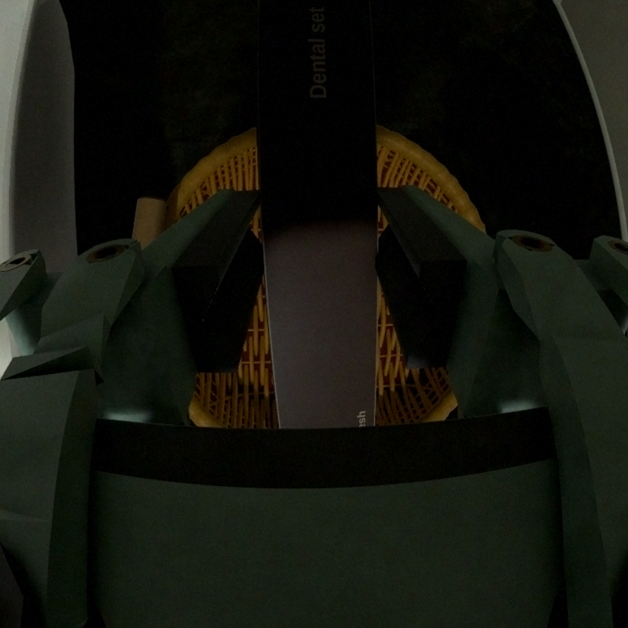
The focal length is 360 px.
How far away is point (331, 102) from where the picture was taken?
8.3 centimetres

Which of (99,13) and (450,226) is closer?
(450,226)

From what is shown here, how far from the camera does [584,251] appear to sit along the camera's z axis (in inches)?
10.18

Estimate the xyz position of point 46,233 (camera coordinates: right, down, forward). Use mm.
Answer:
(-111, -32, 120)

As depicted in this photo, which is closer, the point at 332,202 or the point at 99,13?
the point at 332,202

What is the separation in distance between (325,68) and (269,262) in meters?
0.054

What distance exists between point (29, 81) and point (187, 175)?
0.099 m

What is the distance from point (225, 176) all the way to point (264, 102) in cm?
12.9

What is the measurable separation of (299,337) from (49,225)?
0.118 m

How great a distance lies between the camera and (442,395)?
213 millimetres

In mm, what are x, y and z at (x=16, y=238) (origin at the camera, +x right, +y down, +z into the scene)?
(-103, -24, 94)

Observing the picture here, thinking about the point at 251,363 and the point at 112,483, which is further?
the point at 251,363

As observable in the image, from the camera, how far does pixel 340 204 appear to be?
3.62 inches

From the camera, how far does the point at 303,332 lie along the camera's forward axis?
102mm

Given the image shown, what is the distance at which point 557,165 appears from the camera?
0.248 metres

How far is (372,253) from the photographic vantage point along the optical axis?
97 mm

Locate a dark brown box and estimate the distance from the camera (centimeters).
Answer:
(316, 117), 8.4 centimeters

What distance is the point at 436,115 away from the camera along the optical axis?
9.18 inches
